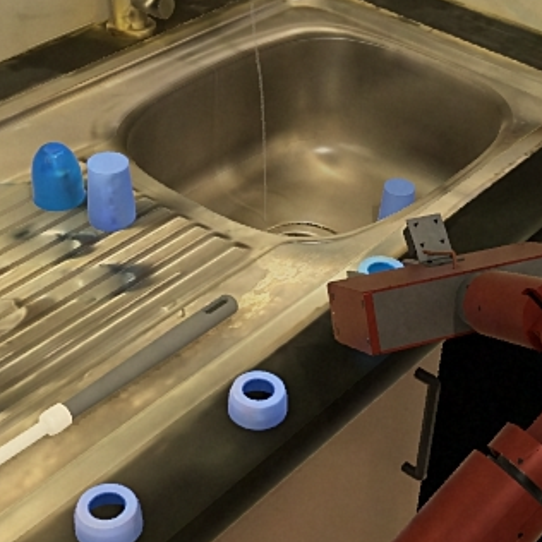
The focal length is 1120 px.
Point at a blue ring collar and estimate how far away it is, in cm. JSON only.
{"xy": [129, 522], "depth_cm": 73.0}
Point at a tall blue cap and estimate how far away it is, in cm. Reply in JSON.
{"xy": [108, 192], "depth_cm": 98.9}
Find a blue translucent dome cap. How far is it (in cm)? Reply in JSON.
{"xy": [55, 180], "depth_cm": 101.5}
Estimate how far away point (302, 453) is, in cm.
83.4
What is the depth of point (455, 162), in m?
1.366
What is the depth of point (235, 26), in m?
1.359
